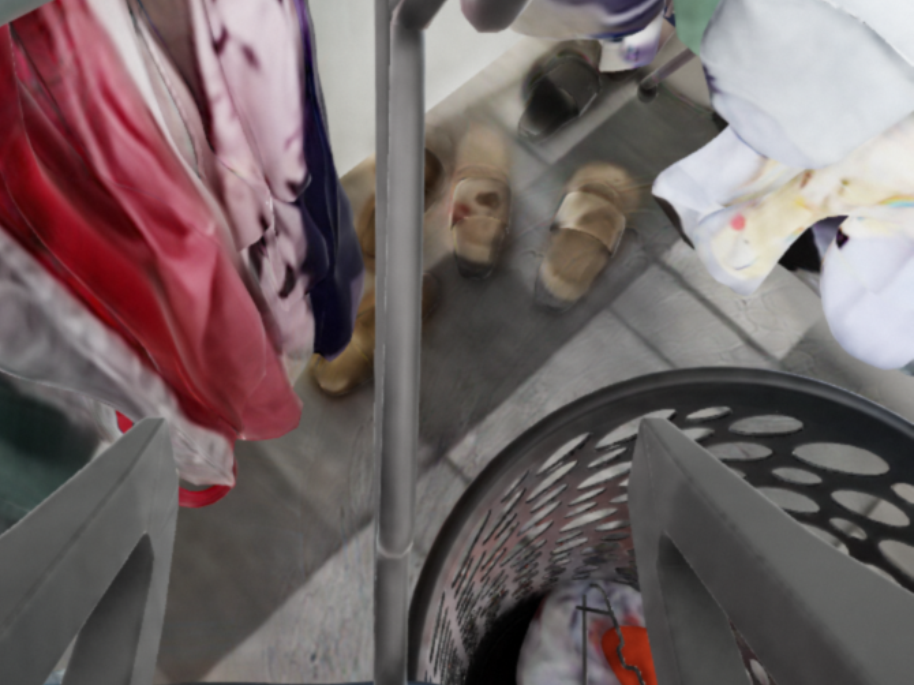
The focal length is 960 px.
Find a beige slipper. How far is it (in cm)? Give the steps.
Location: (566, 268)
Endpoints: (551, 235), (606, 263)
Apparent size = sqrt((606 - 551)^2 + (263 - 235)^2) = 62 px
Physical size: about 8.3 cm
Distance from the camera = focal length * physical size / apparent size = 960 * 8.3 / 62 = 128.5 cm
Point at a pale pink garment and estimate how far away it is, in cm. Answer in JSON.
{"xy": [191, 143], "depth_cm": 50.1}
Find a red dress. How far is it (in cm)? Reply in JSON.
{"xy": [191, 348], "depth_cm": 58.7}
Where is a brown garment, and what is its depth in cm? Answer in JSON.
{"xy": [161, 0], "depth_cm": 43.2}
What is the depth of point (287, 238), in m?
0.652
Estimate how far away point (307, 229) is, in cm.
66.6
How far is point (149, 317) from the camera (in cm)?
48.1
